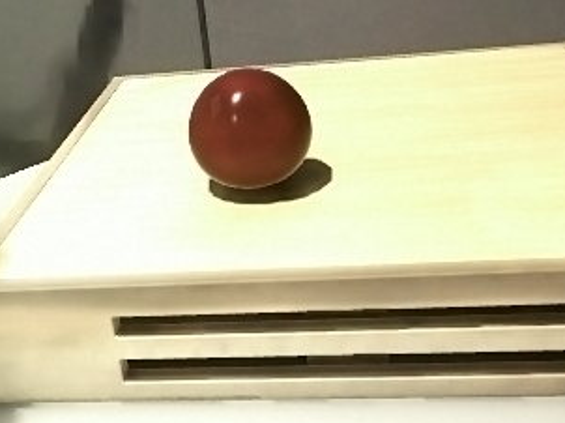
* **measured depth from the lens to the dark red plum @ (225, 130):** 32.8 centimeters
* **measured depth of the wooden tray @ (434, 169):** 35.9 centimeters
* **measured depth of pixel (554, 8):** 107.9 centimeters
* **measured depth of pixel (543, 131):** 38.9 centimeters
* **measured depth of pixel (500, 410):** 29.5 centimeters
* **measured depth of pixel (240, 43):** 118.8 centimeters
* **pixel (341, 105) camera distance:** 44.8 centimeters
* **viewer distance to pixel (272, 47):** 118.1 centimeters
